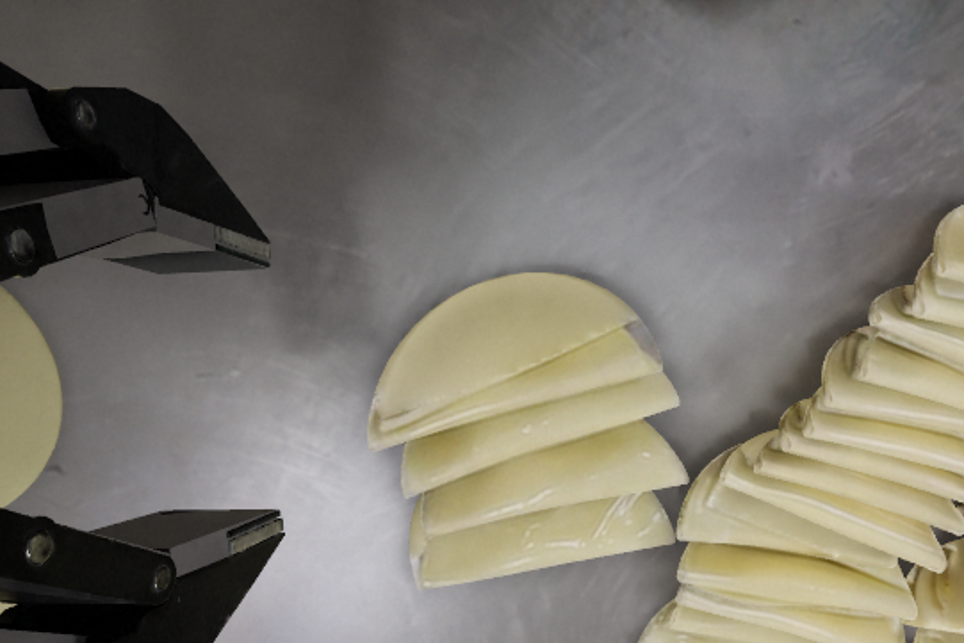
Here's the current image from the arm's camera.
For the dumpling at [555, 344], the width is 1.7 inches.
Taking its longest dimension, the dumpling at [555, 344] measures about 3.4 inches.
